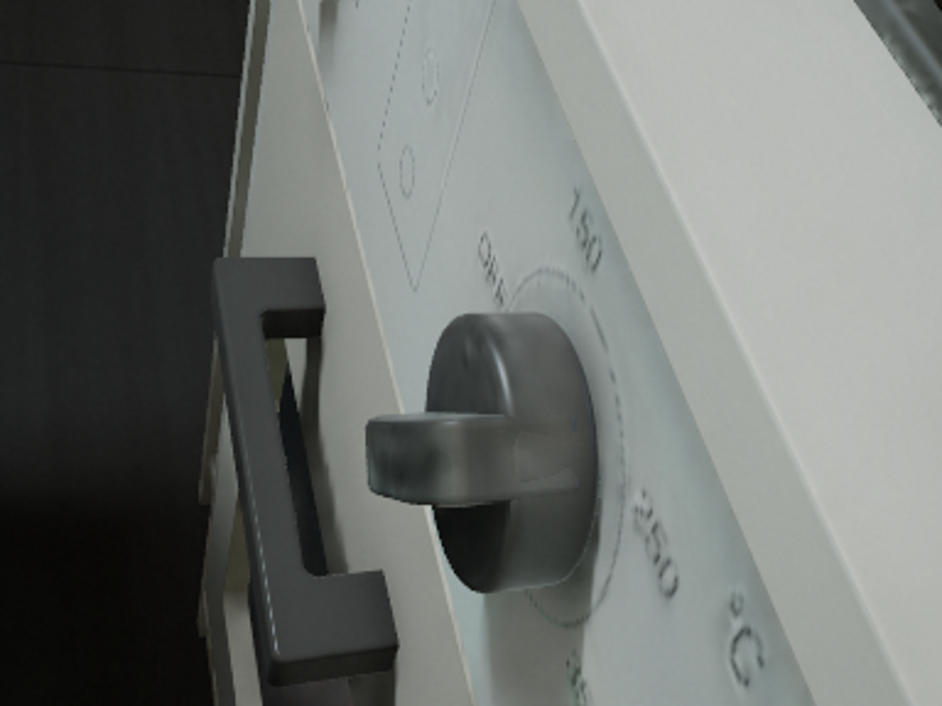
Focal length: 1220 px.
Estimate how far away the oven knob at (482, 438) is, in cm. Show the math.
True size ≈ 3.9 cm
Edges: (482, 311), (482, 592)
Size in pixels = 592 − 311 = 281 px
Depth = focal length × true size / size in pixels = 1220 × 3.9 / 281 = 16.9 cm
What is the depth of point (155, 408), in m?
0.74
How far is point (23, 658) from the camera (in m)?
0.62
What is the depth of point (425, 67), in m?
0.23
